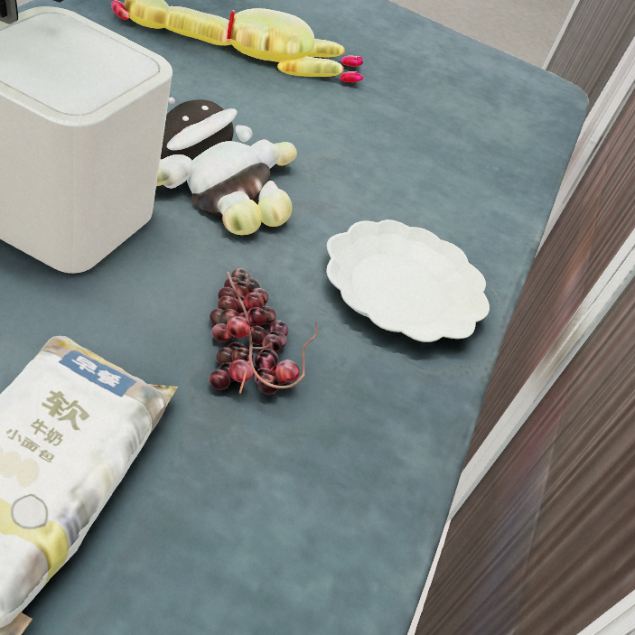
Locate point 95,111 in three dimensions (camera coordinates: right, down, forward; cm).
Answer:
(-16.8, -15.6, 58.2)

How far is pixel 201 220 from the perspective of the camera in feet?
2.530

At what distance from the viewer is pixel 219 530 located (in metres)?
0.545

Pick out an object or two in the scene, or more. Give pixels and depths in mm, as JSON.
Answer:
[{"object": "dark red grapes", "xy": [243, 294], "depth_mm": 690}, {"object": "white bin", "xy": [34, 124], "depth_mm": 572}, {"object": "white flower-shaped plate", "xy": [385, 290], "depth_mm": 759}, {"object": "yellow rubber chicken", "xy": [257, 35], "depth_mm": 982}]

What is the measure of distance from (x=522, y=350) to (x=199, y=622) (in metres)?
0.930

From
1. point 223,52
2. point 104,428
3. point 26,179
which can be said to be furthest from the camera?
point 223,52

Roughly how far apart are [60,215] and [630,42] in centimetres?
107.6

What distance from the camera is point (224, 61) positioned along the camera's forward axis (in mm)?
996

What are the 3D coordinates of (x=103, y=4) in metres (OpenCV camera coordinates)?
(-0.283, -0.415, 1.018)

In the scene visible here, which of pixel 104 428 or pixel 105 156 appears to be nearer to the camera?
pixel 104 428

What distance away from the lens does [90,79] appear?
60.5 centimetres

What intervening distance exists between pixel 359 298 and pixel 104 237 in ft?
0.805

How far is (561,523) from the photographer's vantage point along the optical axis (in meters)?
0.717

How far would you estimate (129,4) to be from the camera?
3.215ft

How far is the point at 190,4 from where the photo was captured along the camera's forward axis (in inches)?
42.48

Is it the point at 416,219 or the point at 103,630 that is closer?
the point at 103,630

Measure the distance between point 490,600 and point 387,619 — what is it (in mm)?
360

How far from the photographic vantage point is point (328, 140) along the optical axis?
0.929 m
